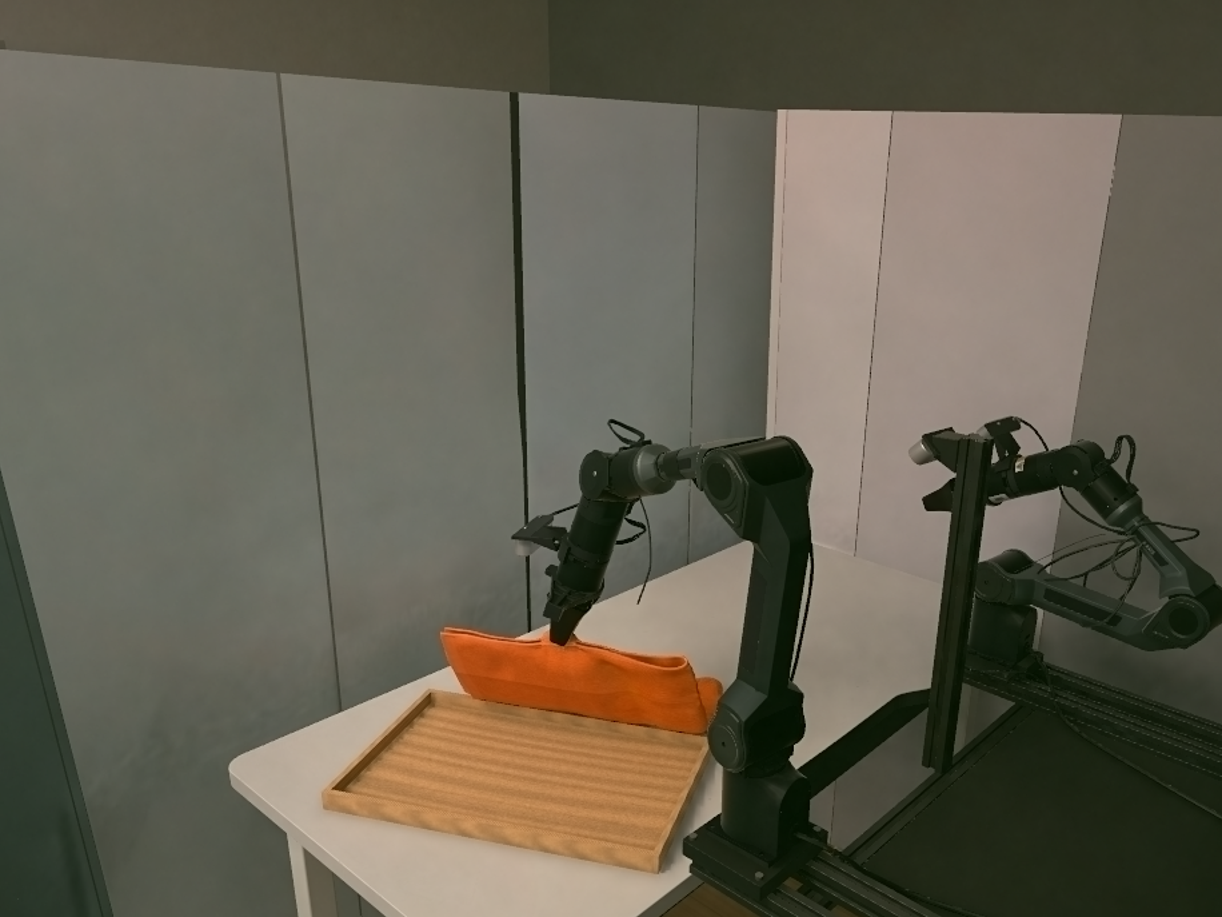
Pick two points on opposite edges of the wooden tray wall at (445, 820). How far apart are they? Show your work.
Real size ≈ 41.0 cm
Endpoints: (328, 798), (650, 861)
Apparent size = √((650 - 328)² + (861 - 798)²) = 328 px
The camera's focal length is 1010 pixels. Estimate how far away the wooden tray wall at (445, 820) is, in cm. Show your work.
Depth = focal length × real size / apparent size = 1010 × 41.0 / 328 = 126.2 cm
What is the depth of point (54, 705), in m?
1.218
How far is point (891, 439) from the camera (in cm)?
195.2
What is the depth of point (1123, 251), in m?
1.617
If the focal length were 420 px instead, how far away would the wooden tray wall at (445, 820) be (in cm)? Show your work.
Depth = focal length × real size / apparent size = 420 × 41.0 / 328 = 52.5 cm
